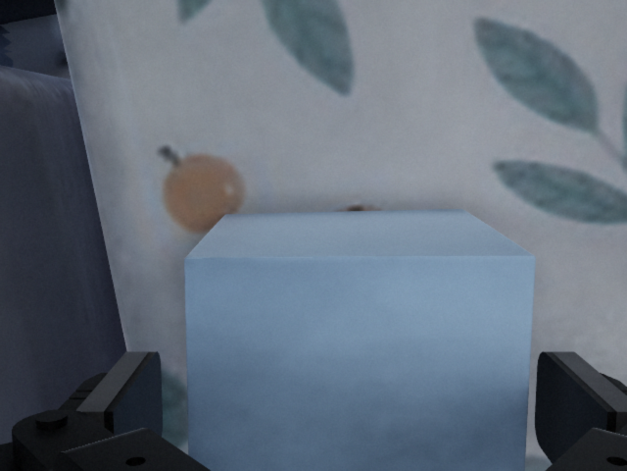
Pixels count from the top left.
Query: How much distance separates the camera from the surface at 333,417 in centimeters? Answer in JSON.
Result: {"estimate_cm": 14.4}
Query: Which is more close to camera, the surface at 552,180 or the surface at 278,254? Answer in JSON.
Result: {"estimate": "surface at 278,254"}
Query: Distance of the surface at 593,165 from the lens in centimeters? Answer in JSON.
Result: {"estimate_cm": 20.5}
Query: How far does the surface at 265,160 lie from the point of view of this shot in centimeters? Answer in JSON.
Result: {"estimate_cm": 20.3}
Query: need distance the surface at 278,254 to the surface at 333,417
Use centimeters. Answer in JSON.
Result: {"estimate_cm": 3.6}
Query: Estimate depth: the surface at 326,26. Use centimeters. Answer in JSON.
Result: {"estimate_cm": 19.8}
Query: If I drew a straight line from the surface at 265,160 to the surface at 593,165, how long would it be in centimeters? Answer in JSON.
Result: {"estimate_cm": 9.7}
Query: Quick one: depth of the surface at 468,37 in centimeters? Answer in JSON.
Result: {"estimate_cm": 19.9}
